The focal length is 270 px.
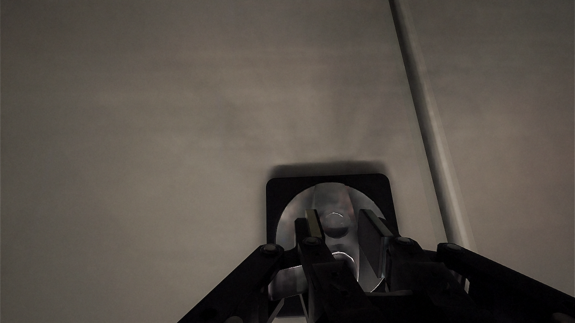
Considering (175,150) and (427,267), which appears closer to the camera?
(427,267)

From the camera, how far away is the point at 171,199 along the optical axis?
7.39 inches

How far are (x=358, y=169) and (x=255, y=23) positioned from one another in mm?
162

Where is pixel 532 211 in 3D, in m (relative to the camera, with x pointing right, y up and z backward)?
(0.163, -0.034, -0.181)

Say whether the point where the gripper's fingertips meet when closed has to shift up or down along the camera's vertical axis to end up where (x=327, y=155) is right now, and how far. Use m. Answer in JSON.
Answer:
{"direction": "up", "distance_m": 0.043}

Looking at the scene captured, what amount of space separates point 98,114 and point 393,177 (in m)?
0.229

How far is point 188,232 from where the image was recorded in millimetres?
180

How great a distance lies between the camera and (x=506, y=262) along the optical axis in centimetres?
16.9

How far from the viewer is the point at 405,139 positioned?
0.204 m

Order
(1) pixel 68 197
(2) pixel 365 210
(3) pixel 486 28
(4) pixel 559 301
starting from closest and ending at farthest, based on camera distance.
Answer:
(4) pixel 559 301, (2) pixel 365 210, (1) pixel 68 197, (3) pixel 486 28

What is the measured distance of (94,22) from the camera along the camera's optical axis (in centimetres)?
24.6

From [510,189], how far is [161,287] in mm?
239

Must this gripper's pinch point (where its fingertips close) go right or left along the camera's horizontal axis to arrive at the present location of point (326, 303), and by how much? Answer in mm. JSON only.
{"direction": "left", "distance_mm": 19}

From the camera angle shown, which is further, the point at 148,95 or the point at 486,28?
the point at 486,28

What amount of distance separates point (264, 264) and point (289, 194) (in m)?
0.084

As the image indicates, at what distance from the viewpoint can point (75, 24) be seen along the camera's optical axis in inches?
9.65

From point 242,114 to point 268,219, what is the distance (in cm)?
8.5

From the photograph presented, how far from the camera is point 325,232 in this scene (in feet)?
0.543

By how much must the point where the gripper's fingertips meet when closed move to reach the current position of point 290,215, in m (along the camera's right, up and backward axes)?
(-0.028, 0.003, -0.016)

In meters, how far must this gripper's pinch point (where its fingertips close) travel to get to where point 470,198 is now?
0.097

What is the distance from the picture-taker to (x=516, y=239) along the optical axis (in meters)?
0.174

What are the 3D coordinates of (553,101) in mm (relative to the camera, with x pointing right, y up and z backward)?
(208, 47, -212)

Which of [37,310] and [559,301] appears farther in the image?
[37,310]

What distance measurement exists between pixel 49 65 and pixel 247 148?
7.35 inches

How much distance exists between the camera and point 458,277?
0.109 metres

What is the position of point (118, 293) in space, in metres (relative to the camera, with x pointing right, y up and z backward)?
(-0.104, -0.081, -0.167)

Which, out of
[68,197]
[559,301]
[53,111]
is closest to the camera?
[559,301]
